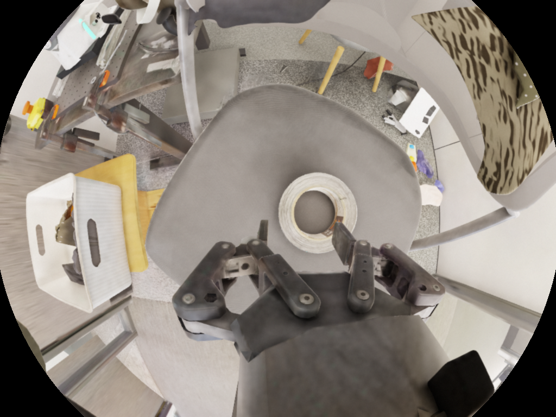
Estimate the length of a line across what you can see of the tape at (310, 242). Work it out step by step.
Actual size ≈ 12.0 cm
Edge pixels: (288, 240), (345, 184)
Size in pixels = √((345 − 288)² + (240 − 184)²) = 80 px
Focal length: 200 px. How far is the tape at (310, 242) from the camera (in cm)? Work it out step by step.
Depth = focal length × actual size / size in pixels = 200 × 12.0 / 80 = 30.0 cm
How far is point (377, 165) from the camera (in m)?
0.333
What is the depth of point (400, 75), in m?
1.130
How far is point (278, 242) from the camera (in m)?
0.334
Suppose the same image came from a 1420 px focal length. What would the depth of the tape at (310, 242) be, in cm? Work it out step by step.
Depth = focal length × actual size / size in pixels = 1420 × 12.0 / 80 = 213.0 cm
